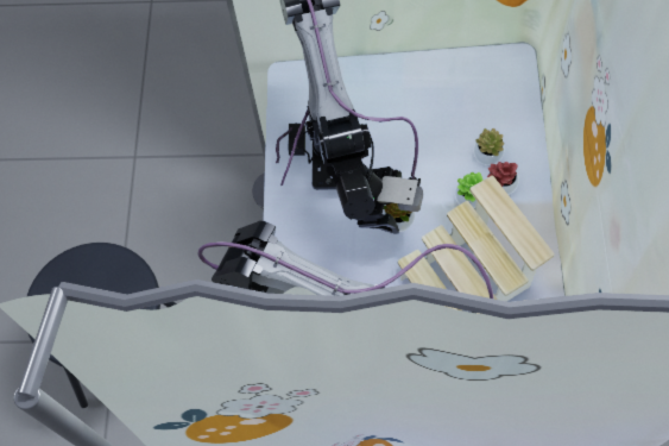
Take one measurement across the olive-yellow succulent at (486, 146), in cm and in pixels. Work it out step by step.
Actual span ≈ 6.3 cm
Edge pixels: (474, 146), (504, 146)
Apparent span = 504 − 474 = 30 px
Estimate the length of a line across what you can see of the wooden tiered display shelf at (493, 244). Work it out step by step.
Actual span ≈ 20.6 cm
Edge pixels: (455, 207), (531, 281)
Apparent span = √((531 − 455)² + (281 − 207)²) = 106 px
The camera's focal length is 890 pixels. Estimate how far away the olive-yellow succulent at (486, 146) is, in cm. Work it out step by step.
Distance from the camera = focal length × actual span ÷ apparent span = 890 × 6.3 ÷ 30 = 186.9 cm
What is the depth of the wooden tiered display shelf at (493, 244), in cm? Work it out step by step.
Distance from the camera = focal length × actual span ÷ apparent span = 890 × 20.6 ÷ 106 = 173.0 cm
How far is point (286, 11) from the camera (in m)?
1.472
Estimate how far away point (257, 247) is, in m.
1.321
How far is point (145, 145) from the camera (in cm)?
278.8
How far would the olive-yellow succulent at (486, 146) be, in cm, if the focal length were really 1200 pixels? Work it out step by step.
Distance from the camera = focal length × actual span ÷ apparent span = 1200 × 6.3 ÷ 30 = 252.0 cm
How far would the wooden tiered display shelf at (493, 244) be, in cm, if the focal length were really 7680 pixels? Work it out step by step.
Distance from the camera = focal length × actual span ÷ apparent span = 7680 × 20.6 ÷ 106 = 1492.5 cm
